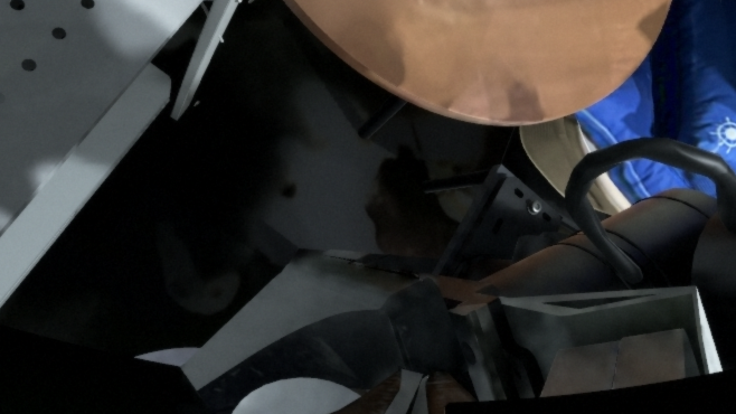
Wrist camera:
What depth would a depth sensor at the camera report for the point at (564,313)? Give it in inches.
Answer:
Around 4.3 inches
Find the depth of the point at (311,266). Give it in inches.
Answer:
Around 7.2 inches
what is distance of the point at (593,311) to the camera
Give it in inches.
Answer:
Around 4.1 inches
If I'm looking through this camera, how far away is the point at (315,354)? Give it in inches.
Answer:
Around 5.5 inches
Work out how far the point at (477,283) is from the camera's viewpoint. Give it in inches.
Answer:
Around 5.8 inches
Next, the distance between the point at (593,311) and the point at (339,321). Give it in inches.
Answer:
Around 2.2 inches
Along the viewing direction, how far away is the point at (420,306)? Give it in inches.
Answer:
Around 4.5 inches
